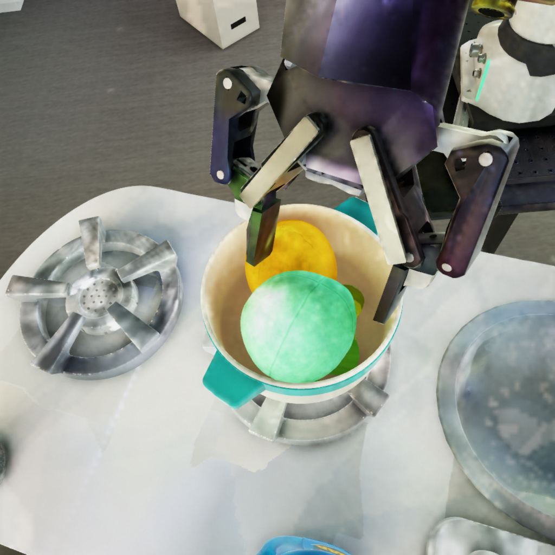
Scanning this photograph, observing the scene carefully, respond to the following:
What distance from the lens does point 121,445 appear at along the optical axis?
1.116 ft

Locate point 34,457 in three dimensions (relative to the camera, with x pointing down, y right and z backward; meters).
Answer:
(0.128, -0.172, -0.341)

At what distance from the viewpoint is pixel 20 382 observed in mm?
369

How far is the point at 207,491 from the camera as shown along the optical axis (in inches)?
12.66

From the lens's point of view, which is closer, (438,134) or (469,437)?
(438,134)

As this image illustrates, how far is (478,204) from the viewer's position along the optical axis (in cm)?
19.4

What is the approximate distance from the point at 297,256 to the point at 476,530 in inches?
7.67

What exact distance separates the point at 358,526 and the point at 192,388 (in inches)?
5.77

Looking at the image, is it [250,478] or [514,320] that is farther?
[514,320]

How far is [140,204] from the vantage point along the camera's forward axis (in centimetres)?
44.4

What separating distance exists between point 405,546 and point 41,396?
27.7 cm

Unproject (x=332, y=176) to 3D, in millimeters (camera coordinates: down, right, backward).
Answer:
(-51, 28, -243)

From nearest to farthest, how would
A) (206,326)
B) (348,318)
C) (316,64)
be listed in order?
(316,64), (348,318), (206,326)

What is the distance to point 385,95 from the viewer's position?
0.650 feet

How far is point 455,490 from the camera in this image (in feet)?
1.019

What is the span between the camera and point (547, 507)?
332 millimetres

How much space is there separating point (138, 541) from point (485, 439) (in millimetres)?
266
